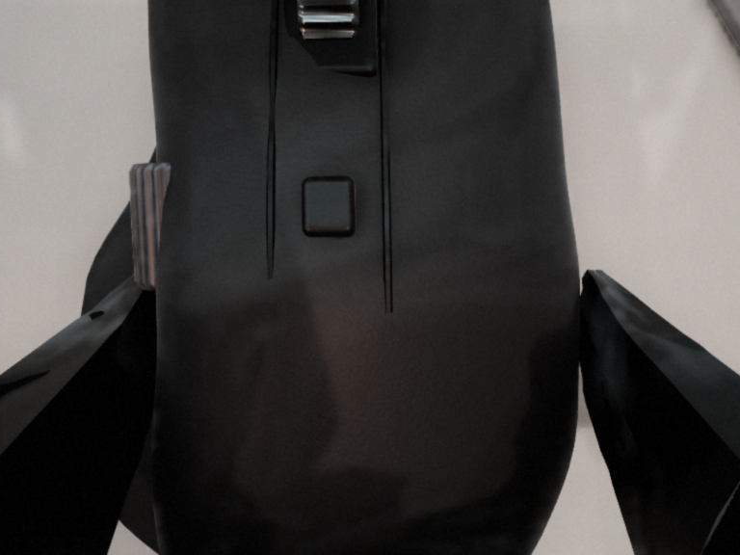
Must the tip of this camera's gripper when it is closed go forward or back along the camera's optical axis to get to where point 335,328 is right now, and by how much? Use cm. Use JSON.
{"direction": "back", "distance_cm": 2.8}

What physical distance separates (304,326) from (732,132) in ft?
0.392

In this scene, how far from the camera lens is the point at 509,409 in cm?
8.9

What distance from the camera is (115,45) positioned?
0.498ft

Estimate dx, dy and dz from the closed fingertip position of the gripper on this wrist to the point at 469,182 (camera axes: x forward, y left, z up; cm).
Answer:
(-2.1, -1.2, 1.6)

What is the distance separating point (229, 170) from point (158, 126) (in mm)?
15

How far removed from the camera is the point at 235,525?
83 mm

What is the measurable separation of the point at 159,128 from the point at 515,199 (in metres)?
0.046

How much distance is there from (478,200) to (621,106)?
82 mm

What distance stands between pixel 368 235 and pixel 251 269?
0.55 inches

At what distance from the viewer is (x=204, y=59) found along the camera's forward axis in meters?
0.086

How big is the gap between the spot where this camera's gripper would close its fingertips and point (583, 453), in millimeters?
82

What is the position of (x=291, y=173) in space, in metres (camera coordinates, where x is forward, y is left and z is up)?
(0.080, 0.009, 0.012)

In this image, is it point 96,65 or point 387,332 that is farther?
point 96,65

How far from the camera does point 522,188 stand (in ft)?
0.297

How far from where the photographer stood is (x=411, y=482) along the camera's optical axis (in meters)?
0.084

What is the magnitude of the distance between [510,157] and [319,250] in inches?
1.15

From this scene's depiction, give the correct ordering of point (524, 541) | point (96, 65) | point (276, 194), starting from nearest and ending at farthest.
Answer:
point (276, 194), point (524, 541), point (96, 65)

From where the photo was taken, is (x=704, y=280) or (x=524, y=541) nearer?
(x=524, y=541)

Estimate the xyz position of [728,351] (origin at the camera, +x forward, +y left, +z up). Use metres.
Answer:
(0.158, -0.082, -0.017)

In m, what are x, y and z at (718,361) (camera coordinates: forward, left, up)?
(0.081, -0.041, -0.010)

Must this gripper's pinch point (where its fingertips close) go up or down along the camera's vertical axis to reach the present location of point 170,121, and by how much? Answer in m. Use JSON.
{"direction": "up", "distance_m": 0.024}

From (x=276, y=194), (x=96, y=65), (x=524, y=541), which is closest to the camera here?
(x=276, y=194)

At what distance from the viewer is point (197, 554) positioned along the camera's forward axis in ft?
0.287

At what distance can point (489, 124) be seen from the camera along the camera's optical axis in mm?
89

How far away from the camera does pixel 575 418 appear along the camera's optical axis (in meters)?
0.103
